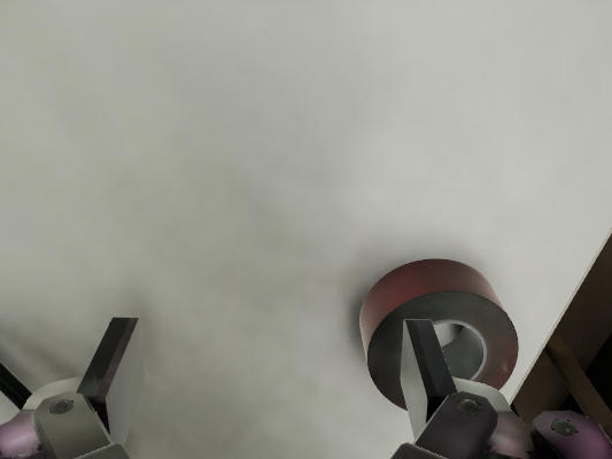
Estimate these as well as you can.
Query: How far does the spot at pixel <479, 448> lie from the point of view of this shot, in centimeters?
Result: Roughly 13.6 centimeters.
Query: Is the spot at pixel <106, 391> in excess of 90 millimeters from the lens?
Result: yes
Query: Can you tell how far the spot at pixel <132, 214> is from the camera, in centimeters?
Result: About 23.6 centimeters.
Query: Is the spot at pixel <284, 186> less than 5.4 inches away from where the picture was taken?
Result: no
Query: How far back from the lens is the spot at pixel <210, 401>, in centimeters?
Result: It's about 27.0 centimeters away.
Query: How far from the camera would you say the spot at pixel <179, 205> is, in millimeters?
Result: Approximately 235 millimeters.
